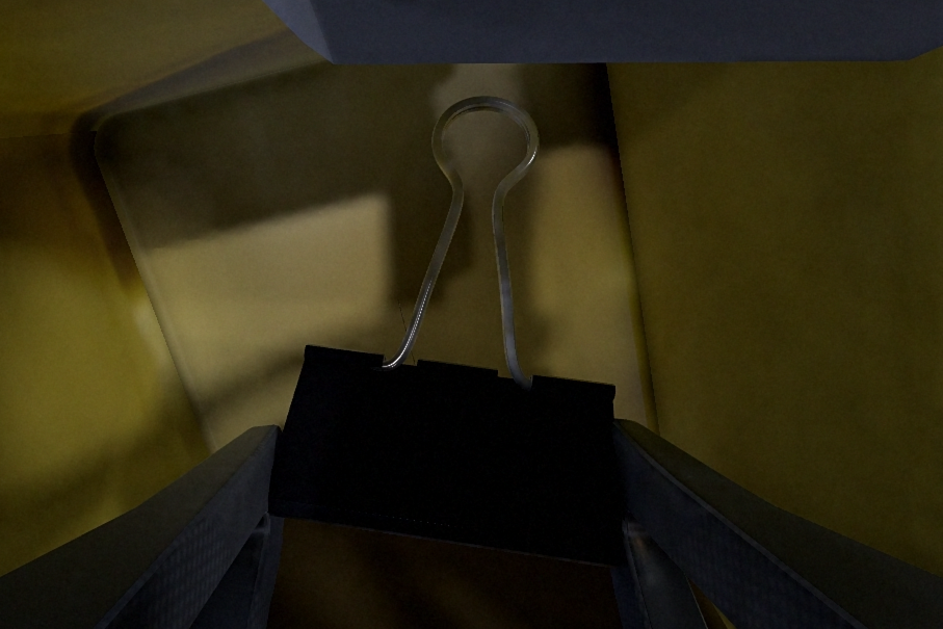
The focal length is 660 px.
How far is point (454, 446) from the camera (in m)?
0.101
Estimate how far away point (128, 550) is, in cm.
6.3
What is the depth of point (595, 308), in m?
0.160
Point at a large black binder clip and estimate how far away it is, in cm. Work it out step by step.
Location: (387, 419)
Opposite edges: (441, 541), (509, 101)
Size in pixels = √((509 − 441)² + (541 − 101)²) = 445 px
True size ≈ 7.5 cm
Distance = focal length × true size / size in pixels = 660 × 7.5 / 445 = 11.1 cm
